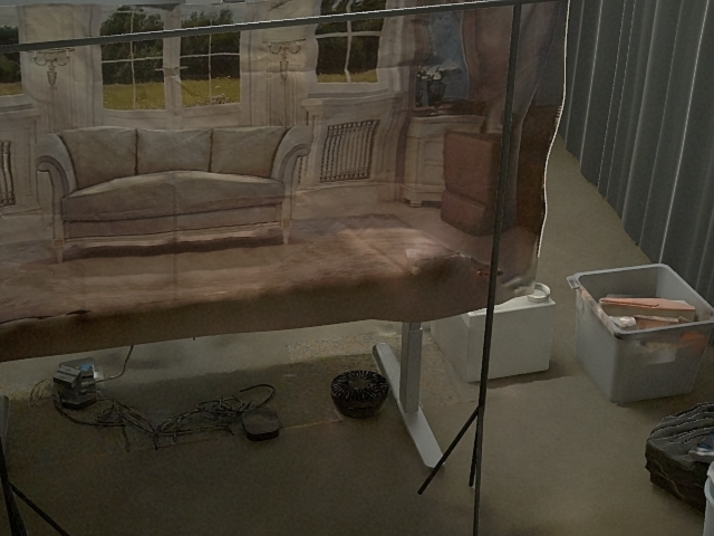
The distance between the lens and the light orange board located at (673, 305) is 4.6m.
Between the power supply located at (74, 374) and the spot at pixel (167, 47), the one lying at greater depth is the power supply located at (74, 374).
Checking the black fan located at (348, 386) against the spot at pixel (238, 181), the one with less depth is the spot at pixel (238, 181).
